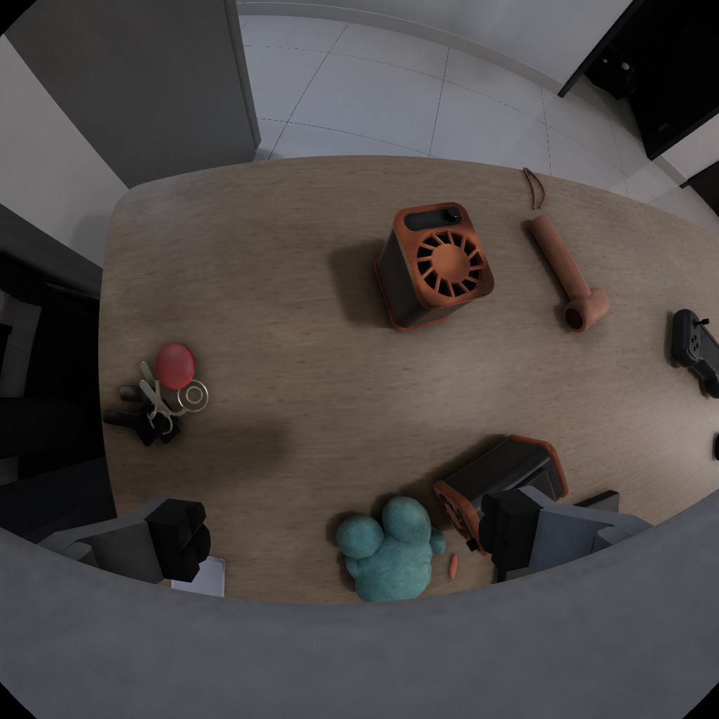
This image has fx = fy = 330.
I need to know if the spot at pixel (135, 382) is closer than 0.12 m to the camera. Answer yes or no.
no
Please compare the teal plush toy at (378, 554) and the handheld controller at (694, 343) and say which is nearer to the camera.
the teal plush toy
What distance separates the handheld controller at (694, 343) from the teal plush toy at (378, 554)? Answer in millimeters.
roughly 503 mm
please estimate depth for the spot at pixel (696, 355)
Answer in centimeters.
roughly 30.3 cm
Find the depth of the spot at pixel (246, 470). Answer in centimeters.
roughly 27.1 cm
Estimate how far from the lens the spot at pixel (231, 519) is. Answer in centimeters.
roughly 26.5 cm
